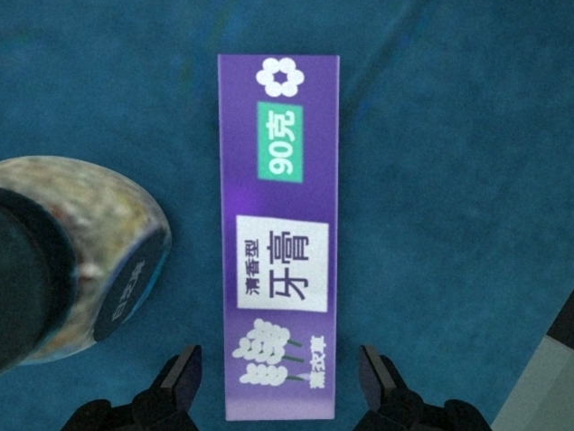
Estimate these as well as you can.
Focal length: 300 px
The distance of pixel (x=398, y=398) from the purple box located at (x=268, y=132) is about 0.13 m.
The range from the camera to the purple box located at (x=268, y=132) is 0.14 m.
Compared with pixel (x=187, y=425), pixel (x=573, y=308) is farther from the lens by 0.19 m.
